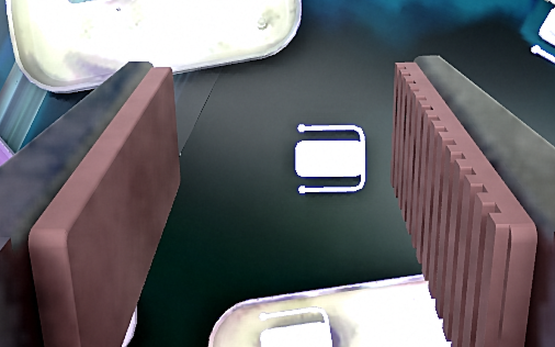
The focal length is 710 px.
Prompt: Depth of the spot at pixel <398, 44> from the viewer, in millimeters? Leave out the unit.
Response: 215

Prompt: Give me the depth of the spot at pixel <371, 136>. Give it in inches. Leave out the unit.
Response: 8.4

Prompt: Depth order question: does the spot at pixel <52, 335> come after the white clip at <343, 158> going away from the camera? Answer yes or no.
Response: No

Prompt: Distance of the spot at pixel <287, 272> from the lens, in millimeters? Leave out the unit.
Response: 213

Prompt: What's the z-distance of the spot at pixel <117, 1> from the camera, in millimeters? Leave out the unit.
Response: 218

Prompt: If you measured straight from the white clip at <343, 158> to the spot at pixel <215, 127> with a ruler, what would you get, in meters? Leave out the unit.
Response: 0.040

